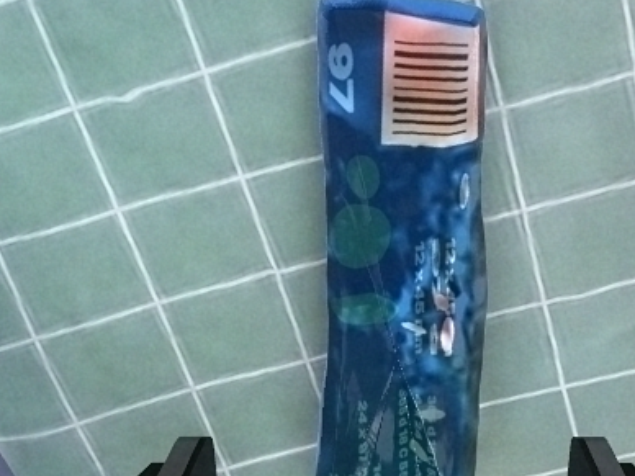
Question: What's the camera depth reading for the blue snack package at pixel (393, 247), in cm?
Answer: Approximately 16.4 cm.

Question: What's the camera depth reading for point (423, 28), in cm?
Answer: Approximately 14.1 cm.

Question: What's the camera depth reading for point (108, 355), in cm?
Answer: Approximately 23.4 cm.

Question: What's the camera depth reading for point (223, 38), in cm?
Answer: Approximately 18.5 cm.

Question: What's the camera depth reading for point (280, 265), in cm?
Answer: Approximately 21.4 cm.

